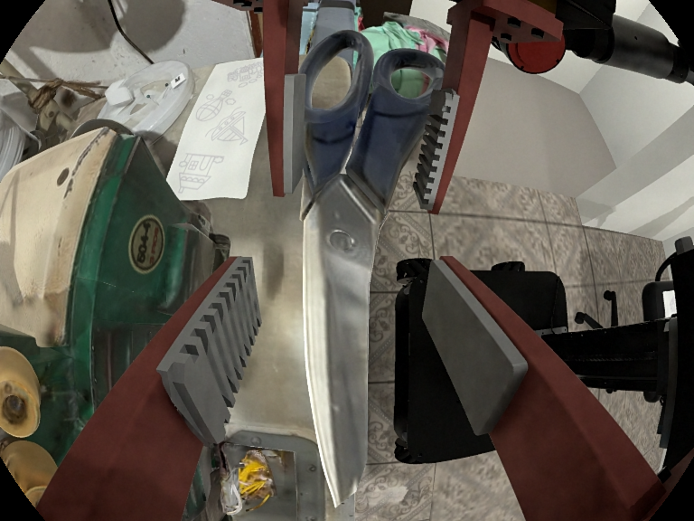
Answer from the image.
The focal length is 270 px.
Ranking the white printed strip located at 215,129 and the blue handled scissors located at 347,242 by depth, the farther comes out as the white printed strip.
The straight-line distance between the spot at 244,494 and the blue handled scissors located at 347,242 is 0.24 m.
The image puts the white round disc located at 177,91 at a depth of 0.24 m.
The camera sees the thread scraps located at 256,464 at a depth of 0.18 m.
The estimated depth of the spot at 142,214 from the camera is 0.11 m.
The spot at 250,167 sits 0.23 m from the camera.
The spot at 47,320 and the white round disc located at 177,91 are 0.29 m apart.
